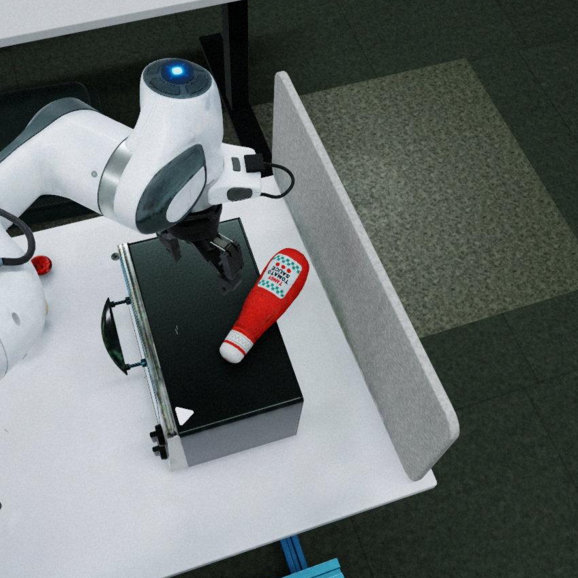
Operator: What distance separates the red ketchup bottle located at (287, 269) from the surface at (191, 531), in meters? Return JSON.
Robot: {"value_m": 0.49}
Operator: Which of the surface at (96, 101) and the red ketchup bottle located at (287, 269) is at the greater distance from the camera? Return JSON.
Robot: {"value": "surface at (96, 101)"}
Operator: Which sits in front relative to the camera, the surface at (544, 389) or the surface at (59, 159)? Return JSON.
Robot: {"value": "surface at (59, 159)"}
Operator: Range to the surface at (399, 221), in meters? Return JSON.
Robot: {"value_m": 2.27}
